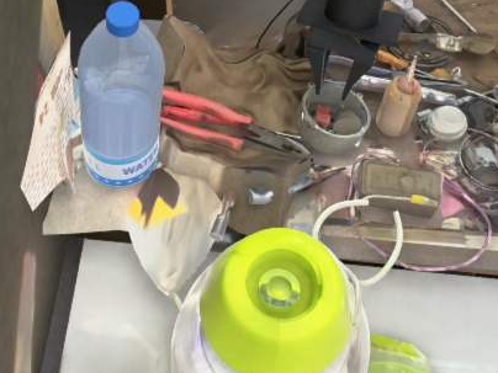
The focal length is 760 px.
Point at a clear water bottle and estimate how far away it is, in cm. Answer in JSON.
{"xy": [126, 137], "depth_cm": 77.3}
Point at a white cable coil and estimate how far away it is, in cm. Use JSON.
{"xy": [316, 228], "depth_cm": 81.2}
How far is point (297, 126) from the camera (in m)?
0.903
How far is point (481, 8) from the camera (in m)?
1.033
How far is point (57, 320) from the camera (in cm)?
95.0
